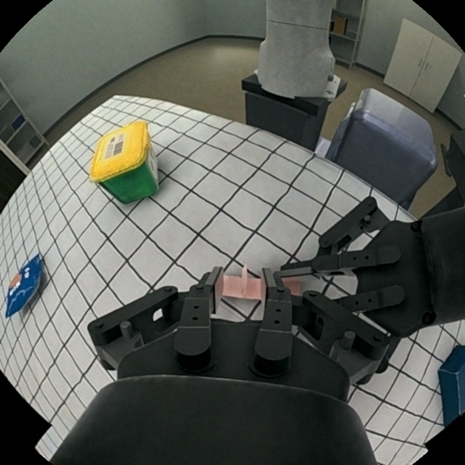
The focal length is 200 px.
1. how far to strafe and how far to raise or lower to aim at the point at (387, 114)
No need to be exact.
28 cm right and 24 cm up, roughly.
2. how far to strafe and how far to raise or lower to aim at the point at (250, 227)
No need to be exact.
1 cm right and 3 cm up, roughly.
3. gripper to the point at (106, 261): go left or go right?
I'm going with left.
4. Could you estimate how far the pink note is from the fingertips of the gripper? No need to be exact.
The gap is 3 cm.
